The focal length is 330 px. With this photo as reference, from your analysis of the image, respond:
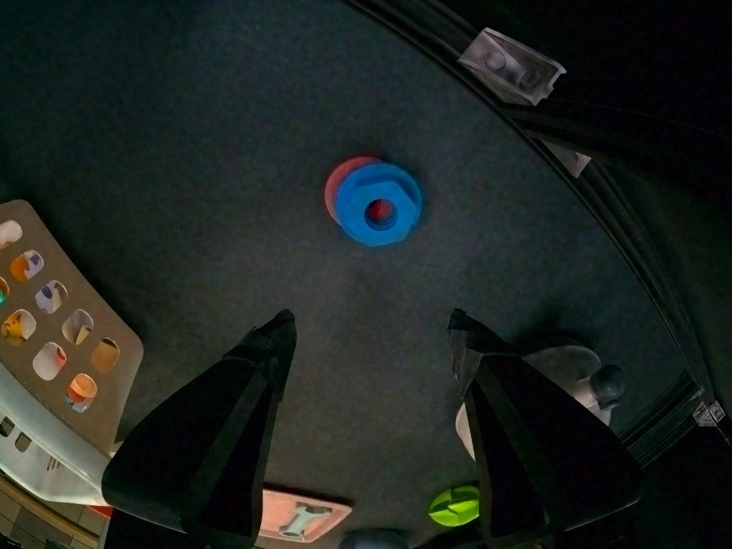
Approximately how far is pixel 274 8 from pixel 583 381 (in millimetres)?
254

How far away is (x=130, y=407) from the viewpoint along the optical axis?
0.795 feet

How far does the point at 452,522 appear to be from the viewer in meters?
0.301

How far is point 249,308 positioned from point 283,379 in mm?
97

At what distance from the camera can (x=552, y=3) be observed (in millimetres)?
61

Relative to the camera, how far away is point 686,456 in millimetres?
311

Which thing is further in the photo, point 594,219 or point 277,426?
point 277,426

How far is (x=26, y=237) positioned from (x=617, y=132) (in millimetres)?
270

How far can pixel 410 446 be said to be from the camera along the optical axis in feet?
0.873

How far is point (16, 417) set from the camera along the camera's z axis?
0.075 meters

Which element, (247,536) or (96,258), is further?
(96,258)

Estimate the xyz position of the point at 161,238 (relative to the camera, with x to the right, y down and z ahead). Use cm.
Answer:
(-11.3, -2.0, 16.1)

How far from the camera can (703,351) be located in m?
0.243

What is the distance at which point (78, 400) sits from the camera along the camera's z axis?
0.207 m

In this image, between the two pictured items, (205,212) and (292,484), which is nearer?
(205,212)

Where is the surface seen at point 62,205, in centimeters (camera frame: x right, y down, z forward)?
(-19.0, -4.3, 14.5)

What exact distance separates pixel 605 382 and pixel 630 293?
0.302 ft
